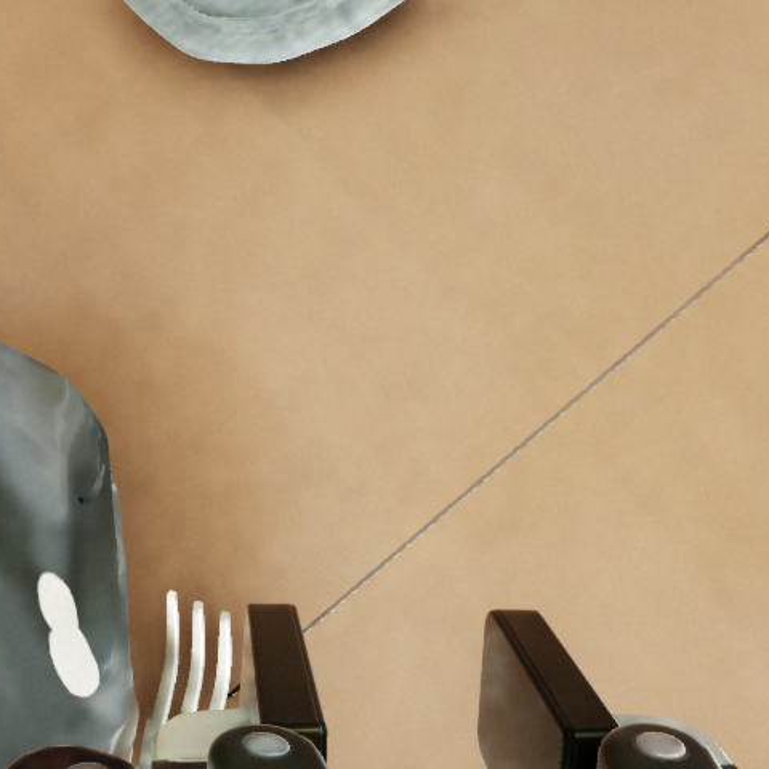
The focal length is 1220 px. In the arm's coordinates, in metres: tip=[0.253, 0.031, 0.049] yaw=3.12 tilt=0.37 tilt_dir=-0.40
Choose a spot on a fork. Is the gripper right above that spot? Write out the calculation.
Fork: pixel (151, 728)
Spot straight below the gripper: (451, 560)
Offset right in the picture: about -0.060 m
Offset up in the picture: about -0.040 m
Picture right, in the arm's axes = (cos(yaw), sin(yaw)) = (cos(3.12), sin(3.12)) = (-1.000, 0.022)
Picture up, in the arm's axes = (-sin(yaw), cos(yaw)) = (-0.022, -1.000)
Move = offset right * picture right + offset up * picture up = -0.060 * (-1.000, 0.022) + (-0.040) * (-0.022, -1.000) = (0.061, 0.039) m
Target = tip + move = (0.253, 0.031) + (0.061, 0.039) = (0.314, 0.070) m
Length of the move = sqrt(0.061^2 + 0.039^2) = 0.072 m
Lined up (within 0.02 m)? 0.072 >= 0.02, so no
